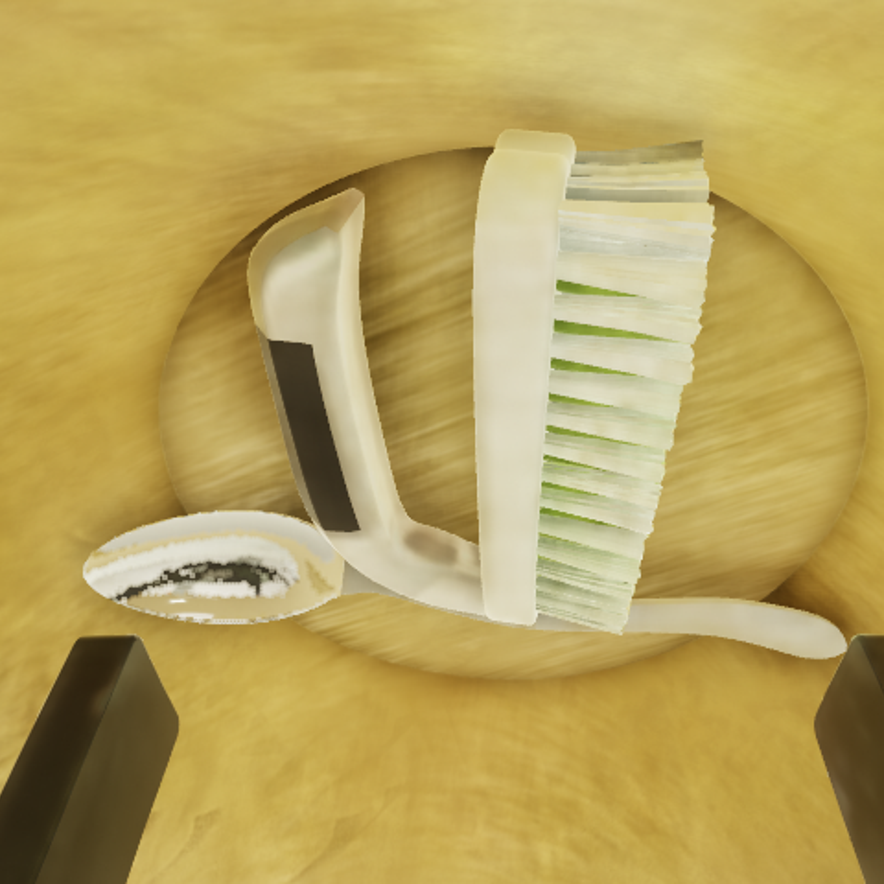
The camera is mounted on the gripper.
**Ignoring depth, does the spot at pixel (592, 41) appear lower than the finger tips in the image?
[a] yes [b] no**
[b] no

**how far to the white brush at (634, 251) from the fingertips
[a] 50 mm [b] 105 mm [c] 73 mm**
[a] 50 mm

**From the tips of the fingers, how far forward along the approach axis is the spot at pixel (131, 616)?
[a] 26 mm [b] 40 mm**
[b] 40 mm

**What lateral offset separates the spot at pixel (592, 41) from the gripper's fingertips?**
Right by 11 mm.

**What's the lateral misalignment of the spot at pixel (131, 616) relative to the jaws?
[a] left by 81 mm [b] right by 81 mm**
[a] left by 81 mm

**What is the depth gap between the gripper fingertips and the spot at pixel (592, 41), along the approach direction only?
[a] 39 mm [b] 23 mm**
[b] 23 mm

